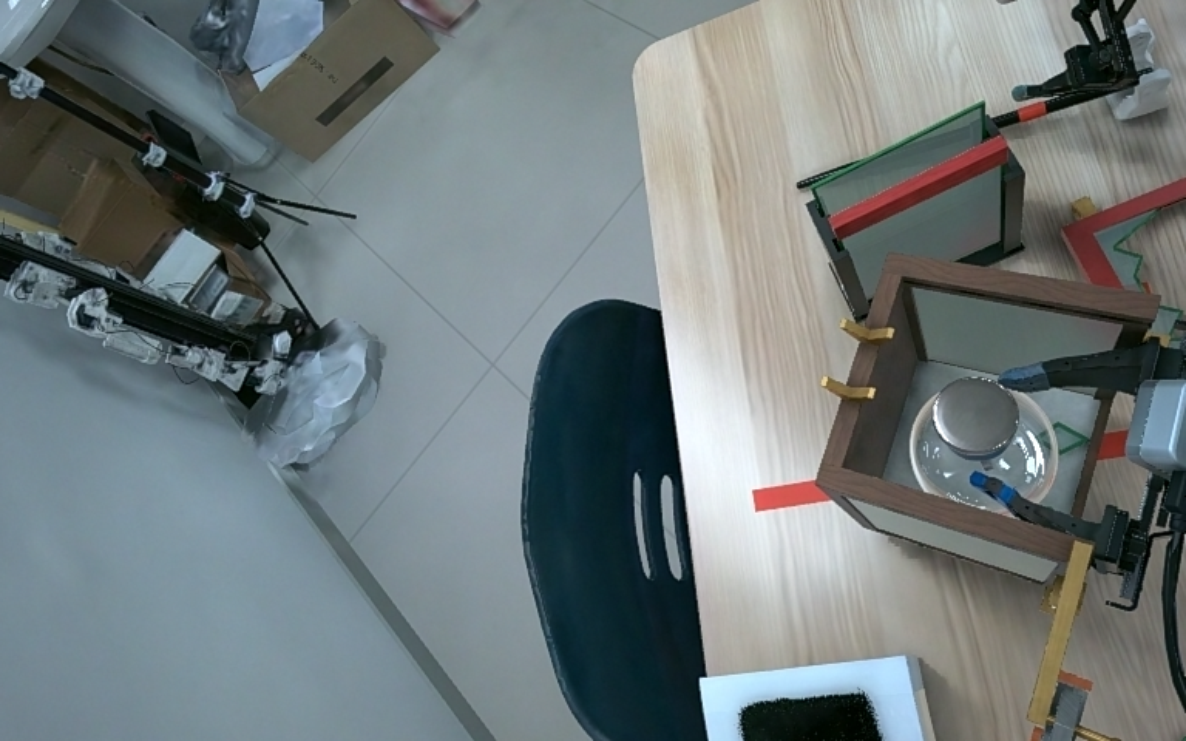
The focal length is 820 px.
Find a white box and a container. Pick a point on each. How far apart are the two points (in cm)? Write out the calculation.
White box: at (896, 680), depth ≈ 58.1 cm
Container: at (990, 422), depth ≈ 47.9 cm
Difference across the image ≈ 18.9 cm
Depth difference = 58.1 - 47.9 = 10.2 cm
Total distance = √(difference across the image² + depth difference²) = √(18.9² + 10.2²) = 21.5 cm
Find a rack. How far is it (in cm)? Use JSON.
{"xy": [1013, 209], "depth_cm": 63.7}
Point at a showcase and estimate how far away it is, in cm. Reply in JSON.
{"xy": [981, 335], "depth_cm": 56.3}
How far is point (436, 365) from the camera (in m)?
1.858
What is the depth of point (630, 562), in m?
0.799
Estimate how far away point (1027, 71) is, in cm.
74.6
